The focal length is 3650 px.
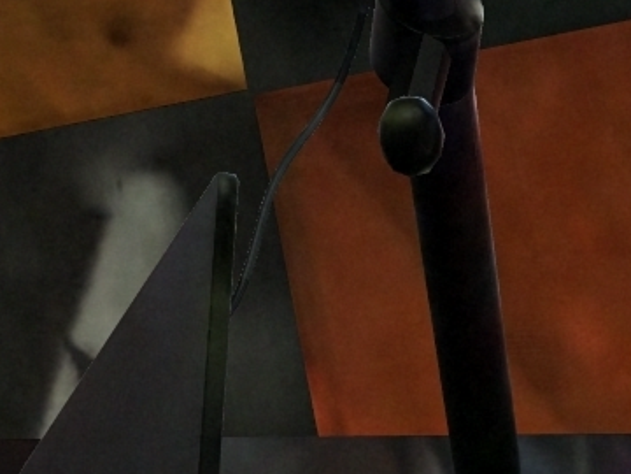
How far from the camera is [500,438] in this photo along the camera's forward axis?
1.466 meters

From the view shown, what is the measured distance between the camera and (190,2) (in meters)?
2.785

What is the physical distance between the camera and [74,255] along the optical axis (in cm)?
266.3

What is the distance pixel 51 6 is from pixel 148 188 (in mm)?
194

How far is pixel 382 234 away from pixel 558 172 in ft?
0.447

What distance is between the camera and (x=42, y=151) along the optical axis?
8.927 ft

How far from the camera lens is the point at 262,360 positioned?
2592 mm

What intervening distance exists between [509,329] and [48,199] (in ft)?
1.196

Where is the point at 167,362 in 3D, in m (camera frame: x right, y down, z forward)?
(-0.049, 0.041, 1.208)

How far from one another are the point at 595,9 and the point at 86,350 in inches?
18.37

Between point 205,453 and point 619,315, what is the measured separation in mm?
1456

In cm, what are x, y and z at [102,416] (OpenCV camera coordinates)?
(-7.4, 6.3, 127.3)

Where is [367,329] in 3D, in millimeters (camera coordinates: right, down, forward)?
(37, 65, 2595)

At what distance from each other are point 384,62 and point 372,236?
1.373 m

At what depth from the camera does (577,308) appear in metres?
2.585

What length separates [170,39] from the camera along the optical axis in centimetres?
276.6

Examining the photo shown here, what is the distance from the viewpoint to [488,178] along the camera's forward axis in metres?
2.659

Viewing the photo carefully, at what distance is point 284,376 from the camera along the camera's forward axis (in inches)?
101.64
